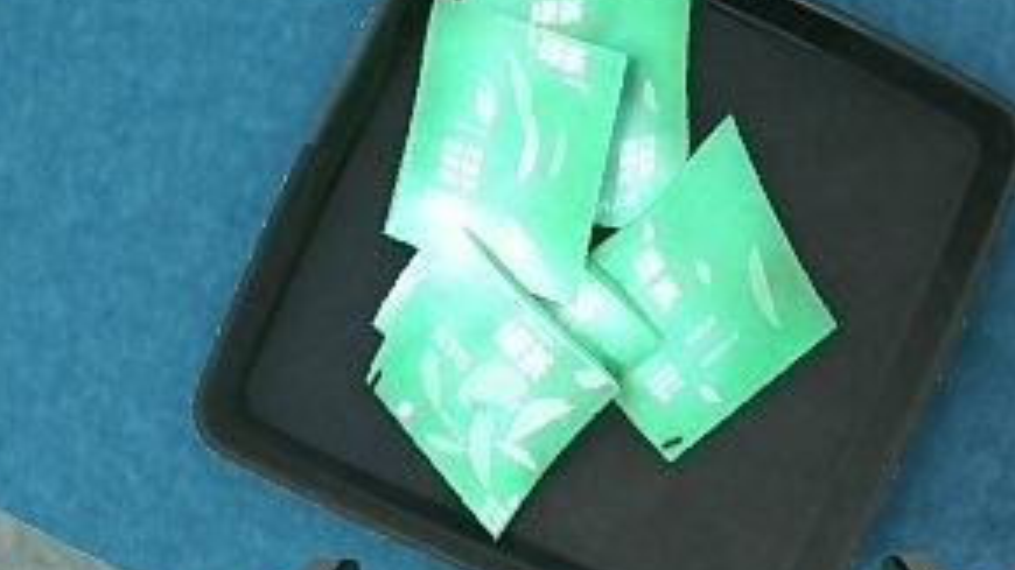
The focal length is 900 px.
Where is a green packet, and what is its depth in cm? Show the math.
Pixel: (512, 414)
Edge pixels: (403, 304), (556, 458)
Size in the image = sqrt((556 - 403)^2 + (458 - 304)^2) = 217 px
Actual size ≈ 9.1 cm
Depth = focal length * actual size / size in the image = 900 * 9.1 / 217 = 37.7 cm
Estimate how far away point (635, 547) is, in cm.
39.2
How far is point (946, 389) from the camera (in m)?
0.39
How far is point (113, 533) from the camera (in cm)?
39.1
